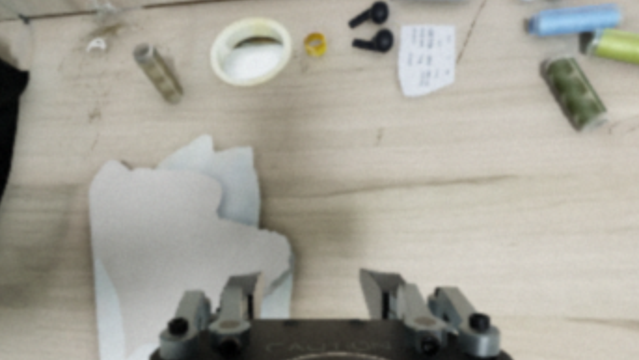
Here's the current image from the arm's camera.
the cream ring @ (265, 27) alignment move from the gripper's centerline: 3.5 centimeters to the left and 17.2 centimeters up
required gripper move to reach pixel (330, 166): 1.9 centimeters to the right, 5.0 centimeters up and 12.0 centimeters forward
lateral move to align with the dark green thread spool @ (582, 96): 18.5 centimeters to the right
the dark green thread spool @ (582, 96) vert. offset from the gripper axis, wrist cam: 9.9 centimeters up
